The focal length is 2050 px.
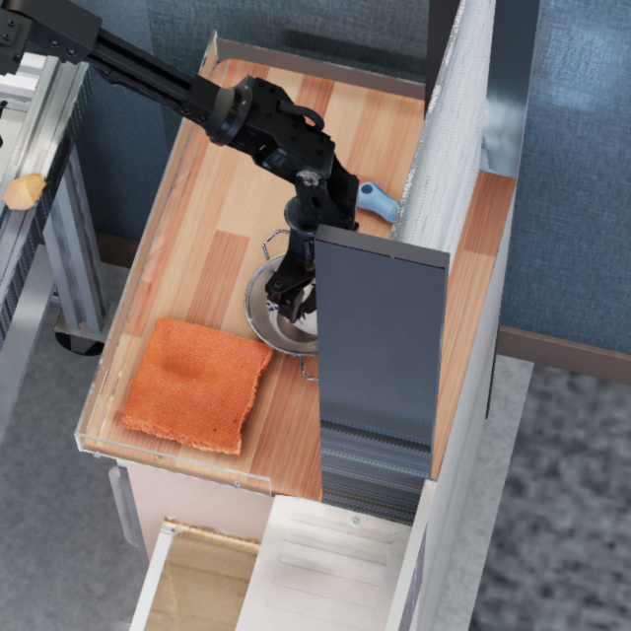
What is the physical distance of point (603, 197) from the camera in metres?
2.024

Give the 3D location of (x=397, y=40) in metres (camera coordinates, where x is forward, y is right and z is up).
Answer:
(1.887, 0.076, 0.253)

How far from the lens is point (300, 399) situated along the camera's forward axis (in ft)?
5.592

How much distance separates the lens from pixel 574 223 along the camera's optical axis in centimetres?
207.9

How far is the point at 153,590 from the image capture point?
175.5cm

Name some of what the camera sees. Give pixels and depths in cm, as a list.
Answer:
- orange cloth [182, 393]: 169.5 cm

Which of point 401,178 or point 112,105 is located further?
point 112,105

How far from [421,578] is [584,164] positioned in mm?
475

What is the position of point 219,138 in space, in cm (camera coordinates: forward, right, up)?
(151.2, -7.1, 13.0)

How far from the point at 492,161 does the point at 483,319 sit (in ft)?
0.458

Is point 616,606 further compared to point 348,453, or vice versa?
point 616,606

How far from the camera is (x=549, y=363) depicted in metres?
2.338

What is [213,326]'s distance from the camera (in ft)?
5.703

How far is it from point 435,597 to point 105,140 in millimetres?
595

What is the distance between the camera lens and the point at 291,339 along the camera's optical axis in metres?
1.729

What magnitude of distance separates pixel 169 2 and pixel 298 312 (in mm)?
414

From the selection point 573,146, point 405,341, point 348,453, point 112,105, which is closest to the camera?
point 405,341

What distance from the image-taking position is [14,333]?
2158mm
